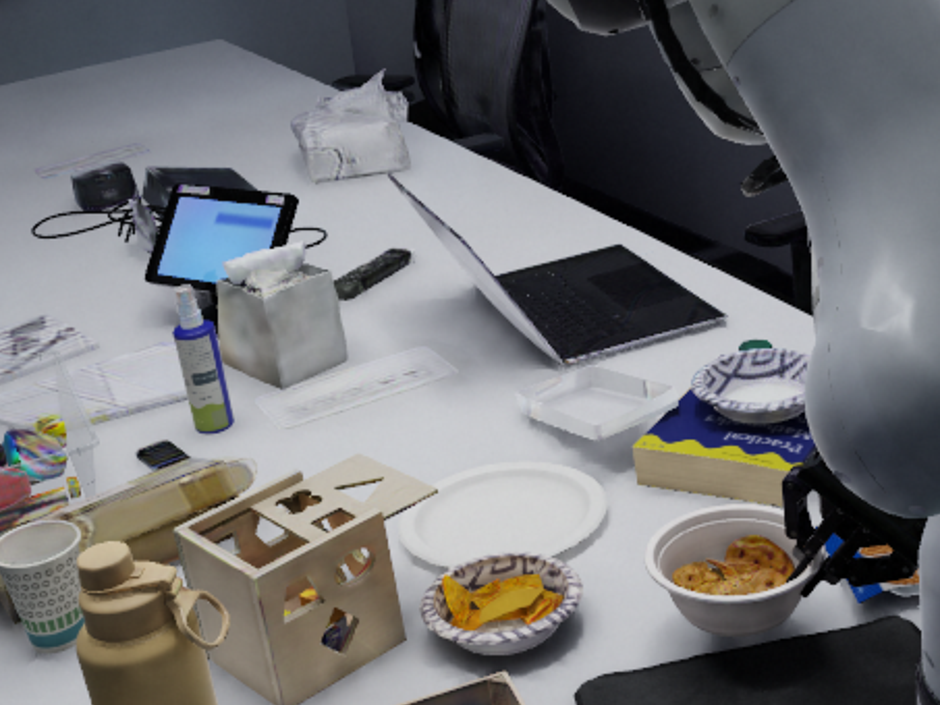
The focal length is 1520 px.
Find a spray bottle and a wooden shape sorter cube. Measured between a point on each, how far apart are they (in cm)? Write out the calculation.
Spray bottle: pixel (202, 361), depth ≈ 187.2 cm
Wooden shape sorter cube: pixel (287, 643), depth ≈ 133.5 cm
Difference in the image plane ≈ 29.5 cm
Depth difference = 187.2 − 133.5 = 53.7 cm
Distance = √(difference in the image plane² + depth difference²) = √(29.5² + 53.7²) = 61.3 cm
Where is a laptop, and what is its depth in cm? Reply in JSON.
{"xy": [534, 301], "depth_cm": 214.8}
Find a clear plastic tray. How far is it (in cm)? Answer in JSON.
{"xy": [598, 415], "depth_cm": 174.2}
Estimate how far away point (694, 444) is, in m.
1.612
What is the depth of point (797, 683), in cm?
128.8
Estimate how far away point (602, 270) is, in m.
2.219
